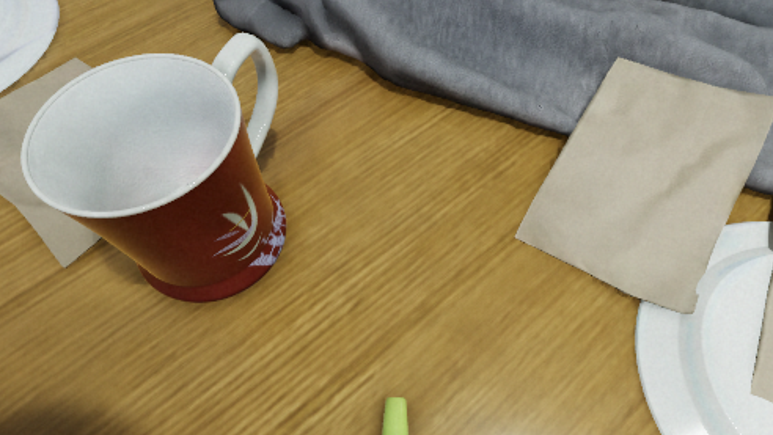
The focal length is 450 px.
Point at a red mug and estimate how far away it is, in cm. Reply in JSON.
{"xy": [172, 135], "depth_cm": 25.2}
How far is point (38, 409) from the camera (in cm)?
23.5
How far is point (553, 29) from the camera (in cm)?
31.9
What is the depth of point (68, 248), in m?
0.274
